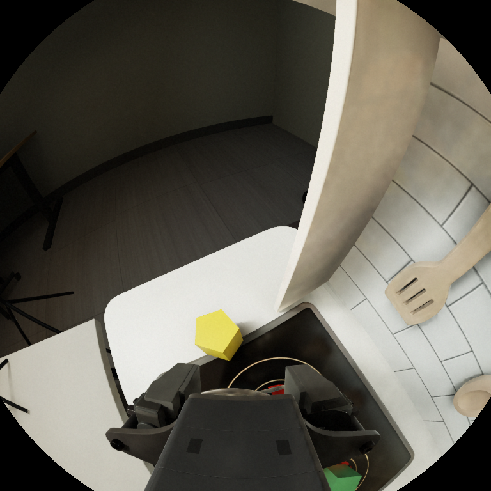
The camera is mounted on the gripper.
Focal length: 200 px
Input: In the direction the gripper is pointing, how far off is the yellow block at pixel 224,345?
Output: Approx. 0.047 metres.
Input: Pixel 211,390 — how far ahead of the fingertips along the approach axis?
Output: Approx. 0.017 metres.
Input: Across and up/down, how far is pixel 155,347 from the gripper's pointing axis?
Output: Left 0.095 metres; down 0.023 metres.
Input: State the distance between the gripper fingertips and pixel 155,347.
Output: Approx. 0.129 metres.
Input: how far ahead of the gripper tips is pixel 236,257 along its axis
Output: Approx. 0.144 metres.
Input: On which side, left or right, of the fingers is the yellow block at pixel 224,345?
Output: Left.
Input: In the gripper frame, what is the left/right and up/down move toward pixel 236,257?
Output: Left 0.010 metres; up 0.078 metres.
